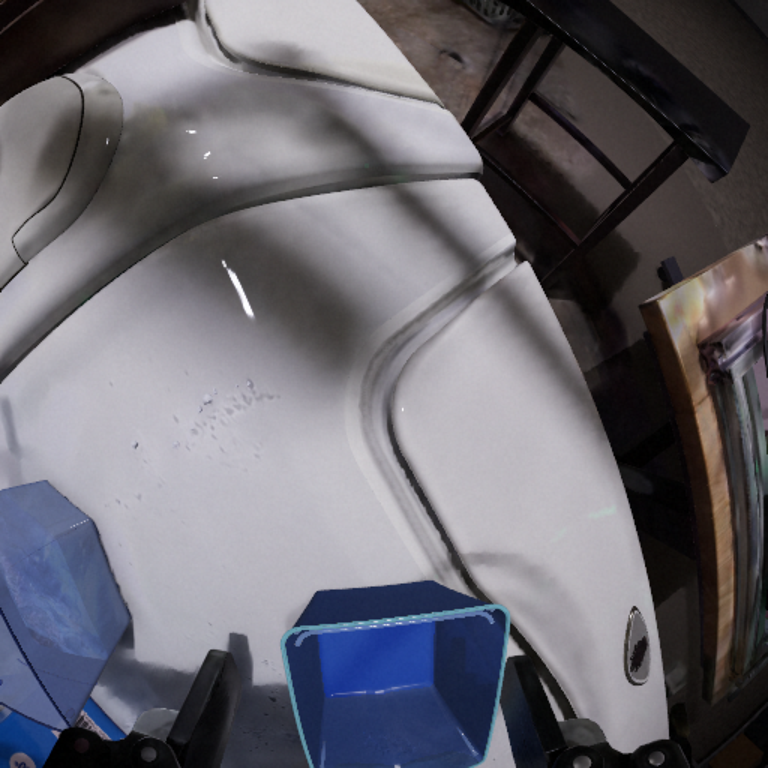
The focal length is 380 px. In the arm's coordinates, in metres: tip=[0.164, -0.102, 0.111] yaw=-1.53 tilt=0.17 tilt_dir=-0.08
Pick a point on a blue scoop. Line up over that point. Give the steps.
Blue scoop: pixel (411, 653)
Spot straight below the gripper: (370, 616)
Error right in the image ≈ 0.016 m
Error up in the image ≈ -0.021 m
Image right, in the arm's axes = (cos(yaw), sin(yaw)) = (cos(-1.53), sin(-1.53)) = (0.041, -0.999)
Image up, in the arm's axes = (-sin(yaw), cos(yaw)) = (0.999, 0.041)
Move = error right × image right + error up × image up = 0.016 × (0.041, -0.999) + (-0.021) × (0.999, 0.041) = (-0.020, -0.017) m
Target = tip + move = (0.164, -0.102) + (-0.020, -0.017) = (0.144, -0.119) m
Distance to move = √((-0.020)² + (-0.017)²) = 0.026 m
Lined up before moving (within 0.02 m)? 0.026 ≥ 0.02, so no
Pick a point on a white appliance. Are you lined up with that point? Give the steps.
White appliance: pixel (560, 540)
Spot straight below the gripper: (370, 616)
Error right in the image ≈ 0.093 m
Error up in the image ≈ 0.009 m
Image right, in the arm's axes = (cos(yaw), sin(yaw)) = (cos(-1.53), sin(-1.53)) = (0.041, -0.999)
Image up, in the arm's axes = (-sin(yaw), cos(yaw)) = (0.999, 0.041)
Move = error right × image right + error up × image up = 0.093 × (0.041, -0.999) + 0.009 × (0.999, 0.041) = (0.013, -0.093) m
Target = tip + move = (0.164, -0.102) + (0.013, -0.093) = (0.177, -0.195) m
Distance to move = √(0.013² + (-0.093)²) = 0.094 m
Lined up (within 0.02 m)? 0.094 ≥ 0.02, so no
